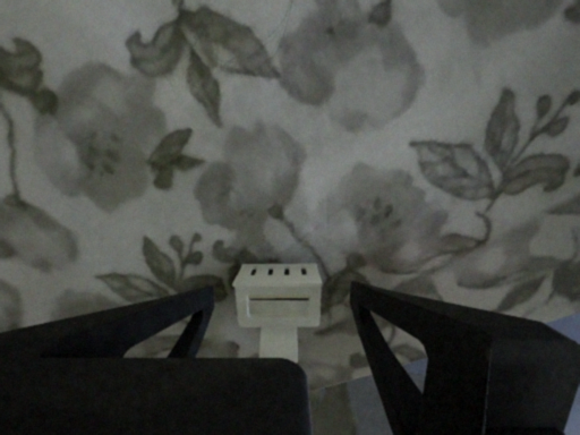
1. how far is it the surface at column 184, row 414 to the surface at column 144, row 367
~1.3 centimeters.
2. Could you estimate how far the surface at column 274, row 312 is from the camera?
~12.7 centimeters.
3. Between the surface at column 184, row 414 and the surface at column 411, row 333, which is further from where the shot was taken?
The surface at column 411, row 333.
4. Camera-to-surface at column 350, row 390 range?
~29.6 centimeters.
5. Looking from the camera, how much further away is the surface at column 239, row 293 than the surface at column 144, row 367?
~7.6 centimeters.
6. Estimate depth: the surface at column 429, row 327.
~5.3 centimeters.
